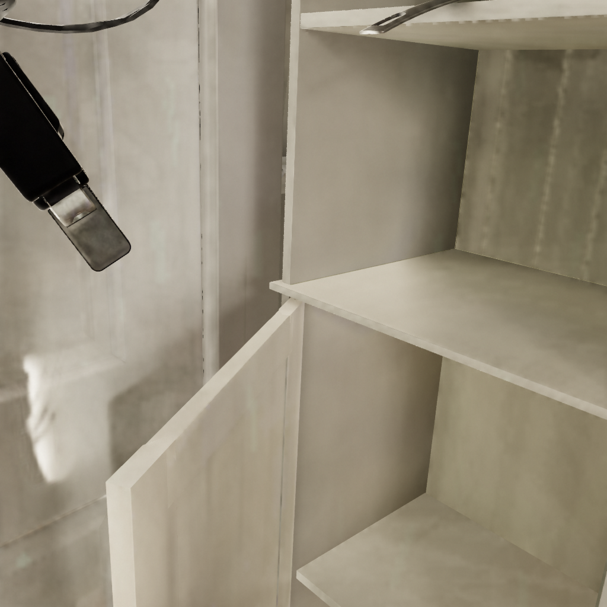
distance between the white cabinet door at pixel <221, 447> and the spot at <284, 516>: 246 mm.
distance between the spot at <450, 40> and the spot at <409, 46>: 54 mm.
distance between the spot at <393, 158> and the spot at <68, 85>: 340 mm.
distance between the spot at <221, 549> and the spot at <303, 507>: 275 mm.
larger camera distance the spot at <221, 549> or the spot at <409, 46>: The spot at <409, 46>.
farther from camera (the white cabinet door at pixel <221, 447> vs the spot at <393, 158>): The spot at <393, 158>.
